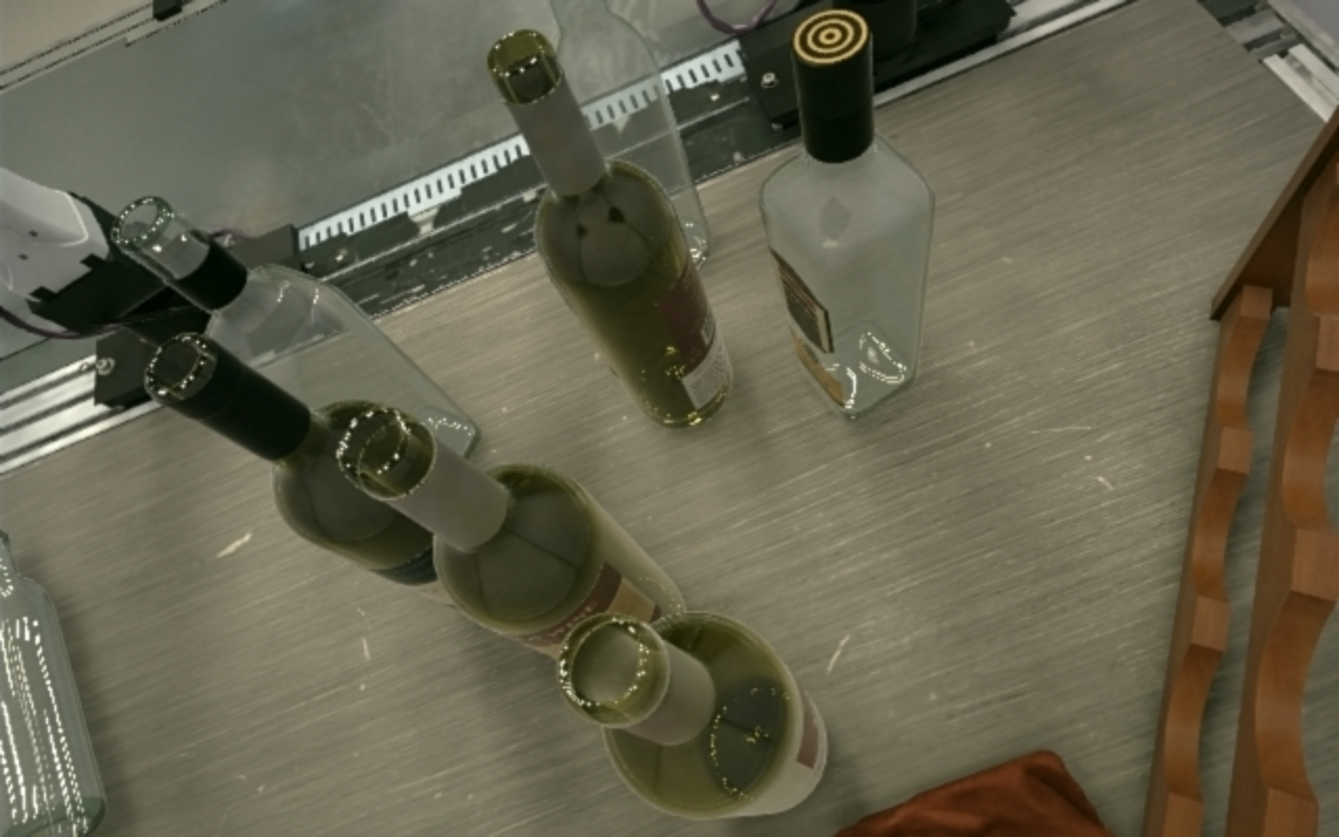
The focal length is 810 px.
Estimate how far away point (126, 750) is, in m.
0.564
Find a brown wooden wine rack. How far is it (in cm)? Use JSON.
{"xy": [1308, 258], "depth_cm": 37.2}
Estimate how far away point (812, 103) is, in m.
0.321
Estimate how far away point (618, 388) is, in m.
0.590
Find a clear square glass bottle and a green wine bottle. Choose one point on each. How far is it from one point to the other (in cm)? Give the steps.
Clear square glass bottle: pixel (848, 321), depth ≈ 41.4 cm
Green wine bottle: pixel (699, 727), depth ≈ 26.3 cm
Difference across the image ≈ 17.0 cm
Depth difference = 41.4 − 26.3 = 15.1 cm
Distance = √(difference across the image² + depth difference²) = √(17.0² + 15.1²) = 22.7 cm
